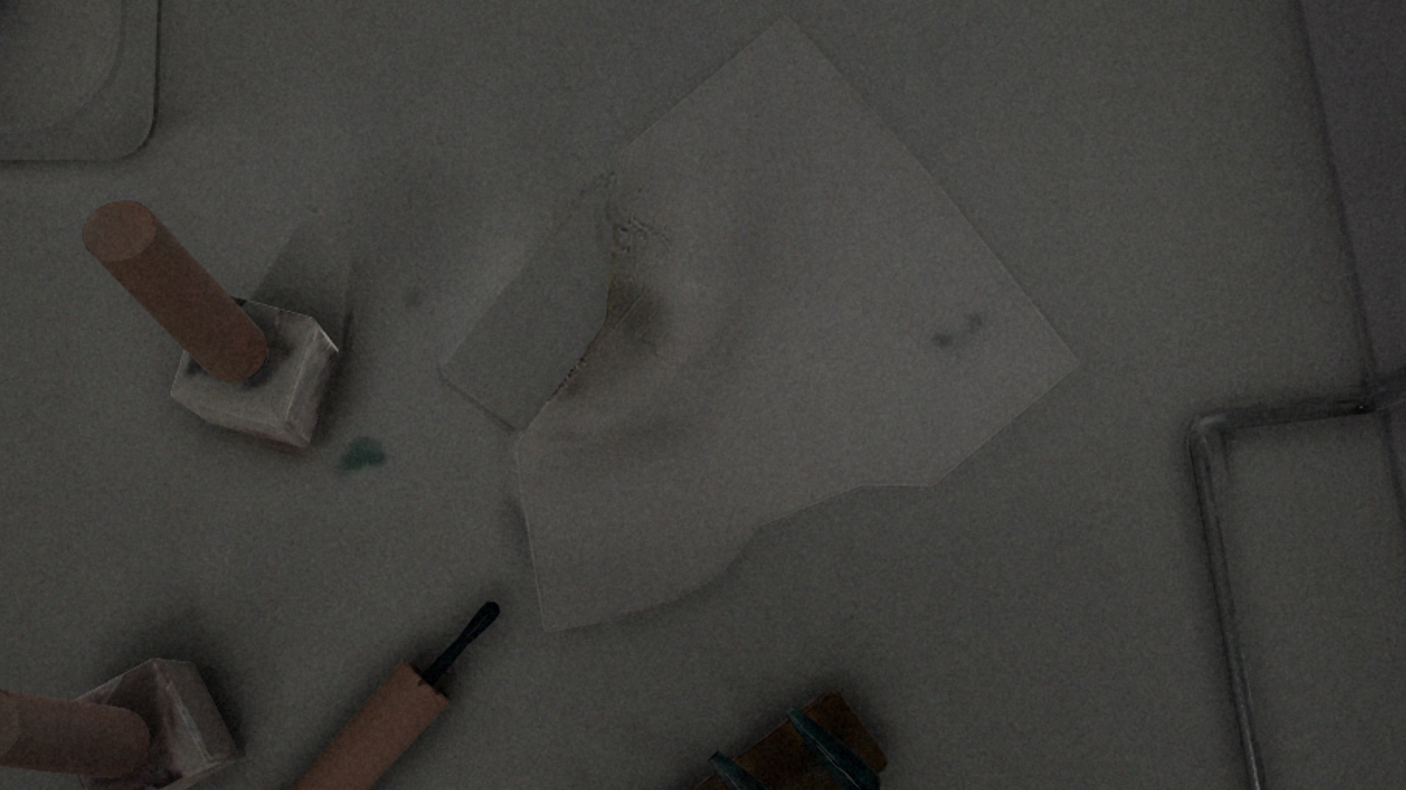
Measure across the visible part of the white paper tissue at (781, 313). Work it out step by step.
True span ≈ 14.3 cm
Endpoints: (527, 524), (938, 184)
Span in pixels = √((938 - 527)² + (524 - 184)²) = 533 px
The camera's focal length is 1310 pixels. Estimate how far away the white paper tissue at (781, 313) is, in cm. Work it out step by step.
Distance from the camera = focal length × true span / span in pixels = 1310 × 14.3 / 533 = 35.1 cm
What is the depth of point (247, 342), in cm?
28.9
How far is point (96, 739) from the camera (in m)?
0.262
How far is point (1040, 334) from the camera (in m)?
0.347
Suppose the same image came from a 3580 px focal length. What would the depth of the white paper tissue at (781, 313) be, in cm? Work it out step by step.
Distance from the camera = focal length × true span / span in pixels = 3580 × 14.3 / 533 = 96.0 cm
